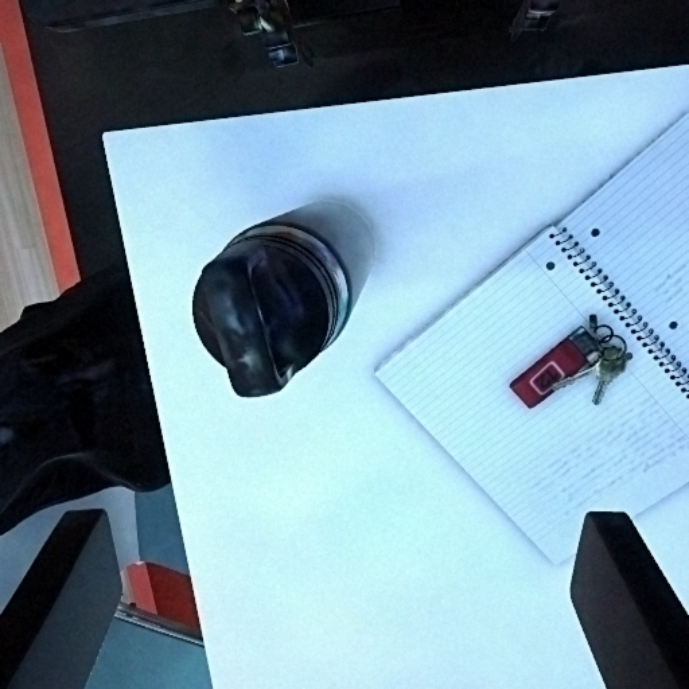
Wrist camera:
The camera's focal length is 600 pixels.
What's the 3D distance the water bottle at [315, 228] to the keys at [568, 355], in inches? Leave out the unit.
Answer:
11.1
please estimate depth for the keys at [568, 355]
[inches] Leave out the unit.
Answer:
20.5
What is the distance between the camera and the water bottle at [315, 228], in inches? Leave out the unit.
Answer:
13.9
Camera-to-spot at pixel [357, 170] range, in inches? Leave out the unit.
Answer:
20.3
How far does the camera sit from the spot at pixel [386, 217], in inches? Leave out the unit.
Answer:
20.7
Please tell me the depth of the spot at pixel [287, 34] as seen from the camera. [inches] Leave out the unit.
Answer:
17.4
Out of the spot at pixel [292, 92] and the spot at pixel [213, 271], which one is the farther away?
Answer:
spot at pixel [292, 92]
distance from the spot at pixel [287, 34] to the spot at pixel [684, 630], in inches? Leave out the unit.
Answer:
18.0
